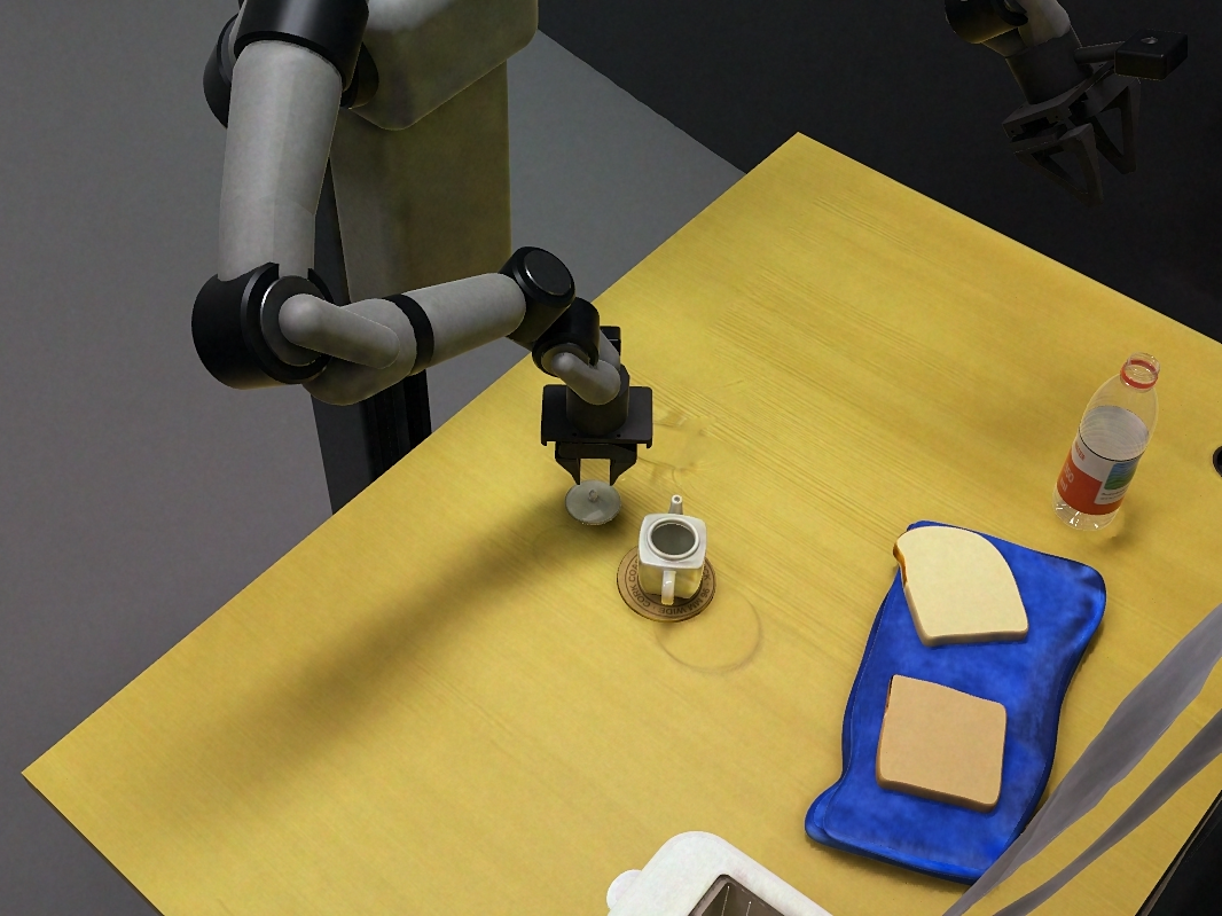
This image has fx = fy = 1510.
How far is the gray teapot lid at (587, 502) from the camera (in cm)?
148.3
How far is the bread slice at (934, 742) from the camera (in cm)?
122.0
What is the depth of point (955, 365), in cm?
160.8
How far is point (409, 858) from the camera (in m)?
1.271
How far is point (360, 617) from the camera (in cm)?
142.6
